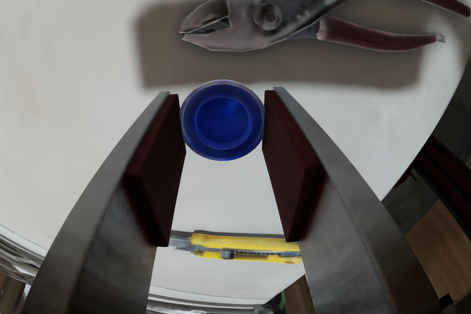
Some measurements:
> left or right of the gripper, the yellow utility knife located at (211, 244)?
left
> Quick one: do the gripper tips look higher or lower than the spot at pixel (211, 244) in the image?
higher
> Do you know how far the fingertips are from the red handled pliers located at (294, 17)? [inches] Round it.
3 inches
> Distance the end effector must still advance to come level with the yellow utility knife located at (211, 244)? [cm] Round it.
5 centimetres
